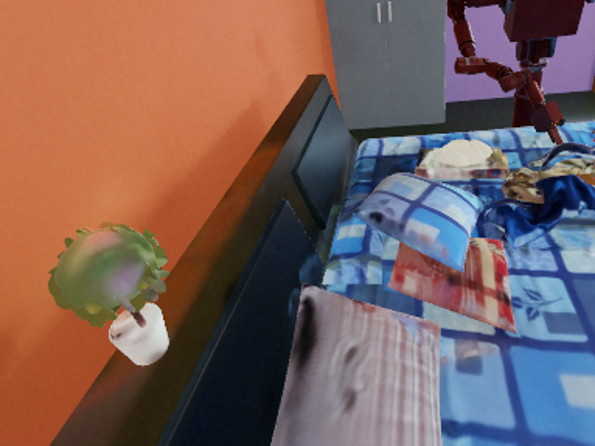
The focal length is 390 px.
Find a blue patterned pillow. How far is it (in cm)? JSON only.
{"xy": [434, 218], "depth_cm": 114.1}
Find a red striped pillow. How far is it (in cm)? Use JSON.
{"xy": [482, 292], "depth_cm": 103.4}
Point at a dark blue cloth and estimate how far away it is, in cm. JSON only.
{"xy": [518, 219], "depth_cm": 128.6}
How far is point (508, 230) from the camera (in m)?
1.272
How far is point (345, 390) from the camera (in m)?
0.804
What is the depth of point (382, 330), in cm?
92.6
